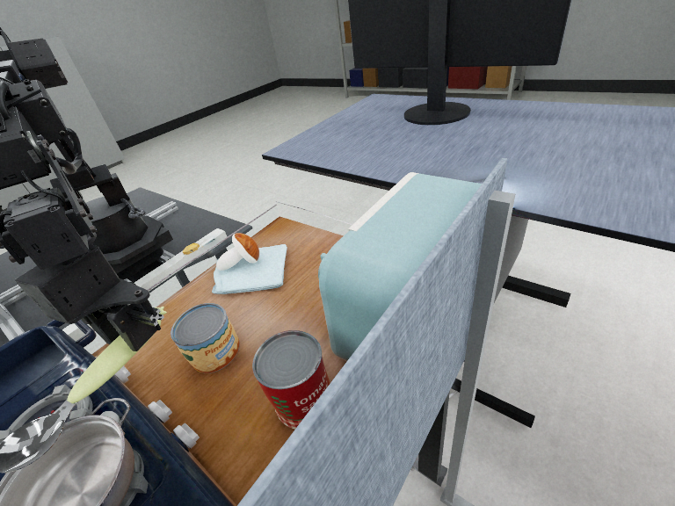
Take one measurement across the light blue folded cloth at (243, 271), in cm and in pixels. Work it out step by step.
True size ≈ 11.9 cm
Edges: (213, 276), (283, 265)
Size in the image = √((283 − 213)² + (276 − 265)²) = 71 px
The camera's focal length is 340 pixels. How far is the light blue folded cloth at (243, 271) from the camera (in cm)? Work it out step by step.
Distance from the camera = focal length × true size / size in the image = 340 × 11.9 / 71 = 57.0 cm
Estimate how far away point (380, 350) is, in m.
0.215
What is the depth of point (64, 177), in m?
0.233
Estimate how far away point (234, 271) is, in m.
0.569
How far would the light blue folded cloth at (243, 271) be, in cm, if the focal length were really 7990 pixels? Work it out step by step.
Distance from the camera = focal length × true size / size in the image = 7990 × 11.9 / 71 = 1339.2 cm
